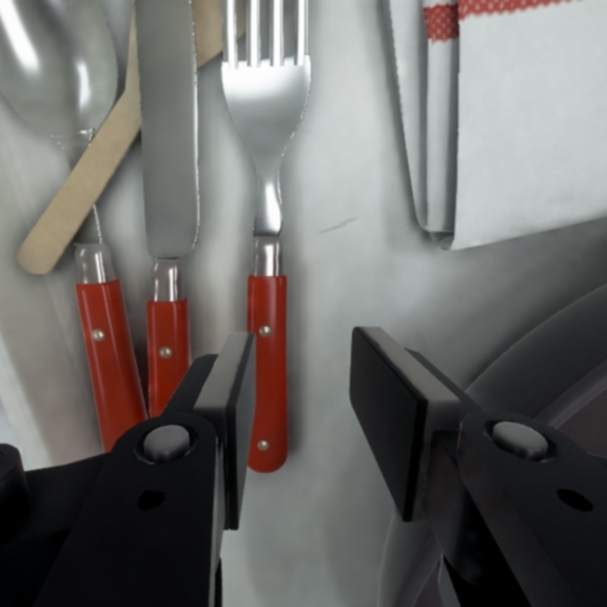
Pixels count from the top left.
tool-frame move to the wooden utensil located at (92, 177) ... 0.07m to the left, 0.05m up, 0.04m forward
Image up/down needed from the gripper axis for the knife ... up
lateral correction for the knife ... left
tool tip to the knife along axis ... 0.04m
